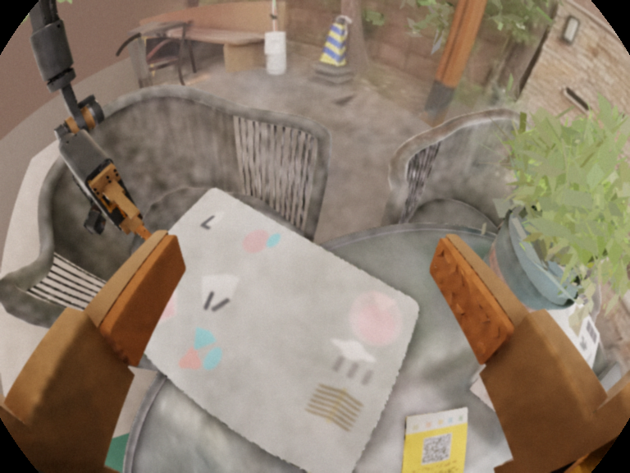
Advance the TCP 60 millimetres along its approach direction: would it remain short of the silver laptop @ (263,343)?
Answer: Yep.
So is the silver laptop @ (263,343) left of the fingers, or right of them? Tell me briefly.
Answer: left
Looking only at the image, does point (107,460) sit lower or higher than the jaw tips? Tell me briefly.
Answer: In the image, point (107,460) appears lower than the jaw tips.
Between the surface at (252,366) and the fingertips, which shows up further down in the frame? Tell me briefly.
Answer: The surface at (252,366) is further down in the frame.
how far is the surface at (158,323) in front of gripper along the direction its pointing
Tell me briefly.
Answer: Looks like 89 millimetres.
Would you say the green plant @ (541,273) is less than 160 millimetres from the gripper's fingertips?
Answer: Nope.
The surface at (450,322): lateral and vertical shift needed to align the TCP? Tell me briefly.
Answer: 167 millimetres to the right and 180 millimetres down, roughly.
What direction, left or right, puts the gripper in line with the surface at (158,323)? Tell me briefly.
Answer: For the surface at (158,323), it's left.
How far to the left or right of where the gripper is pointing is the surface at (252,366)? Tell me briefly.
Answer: For the surface at (252,366): 53 millimetres to the left.
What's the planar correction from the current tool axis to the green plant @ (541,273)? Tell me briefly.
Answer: Go 262 millimetres to the right and 99 millimetres down.
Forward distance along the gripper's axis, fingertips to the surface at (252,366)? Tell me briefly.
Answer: Estimated 62 millimetres.
